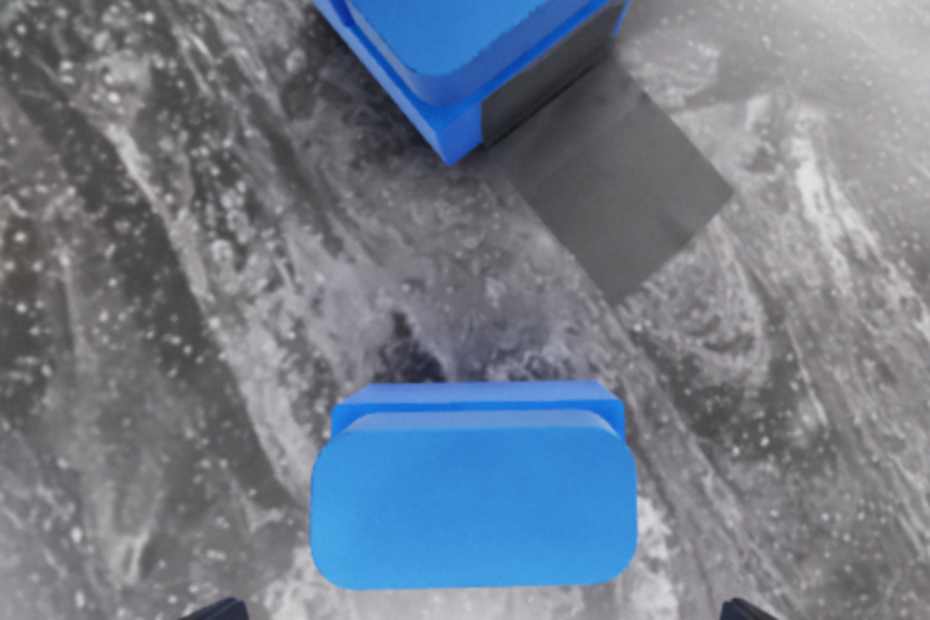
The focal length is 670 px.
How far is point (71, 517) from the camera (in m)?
0.174
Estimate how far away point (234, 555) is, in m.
0.174
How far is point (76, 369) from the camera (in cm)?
17.9
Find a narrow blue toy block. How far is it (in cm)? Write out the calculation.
Location: (467, 476)
Endpoints: (311, 488), (636, 480)
Apparent size = sqrt((636 - 311)^2 + (488 - 480)^2) = 325 px
Physical size: about 5.9 cm
Distance from the camera = focal length * physical size / apparent size = 670 * 5.9 / 325 = 12.2 cm
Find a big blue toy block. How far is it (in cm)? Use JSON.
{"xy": [540, 2], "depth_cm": 13.4}
